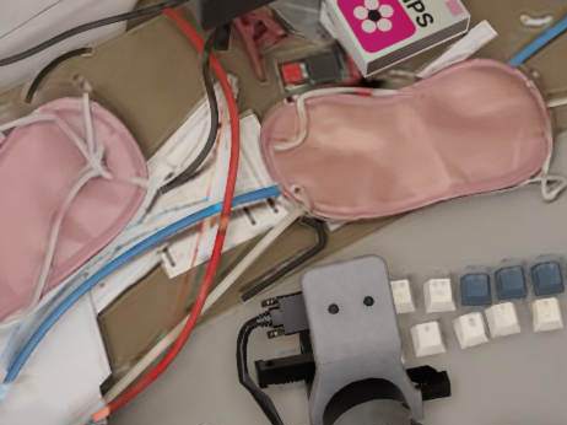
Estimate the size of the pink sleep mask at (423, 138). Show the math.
Real span: about 17.7 cm
Edges: (264, 157), (550, 123)
Span in pixels = sqrt((550 - 264)^2 + (157 - 123)^2) = 288 px
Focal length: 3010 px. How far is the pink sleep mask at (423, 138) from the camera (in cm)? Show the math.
Distance = focal length * real span / span in pixels = 3010 * 17.7 / 288 = 185.0 cm
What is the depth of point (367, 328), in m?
1.669
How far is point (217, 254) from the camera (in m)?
1.801
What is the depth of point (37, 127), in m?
1.822
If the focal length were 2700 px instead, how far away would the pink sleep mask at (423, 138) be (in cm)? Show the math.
Distance = focal length * real span / span in pixels = 2700 * 17.7 / 288 = 165.9 cm
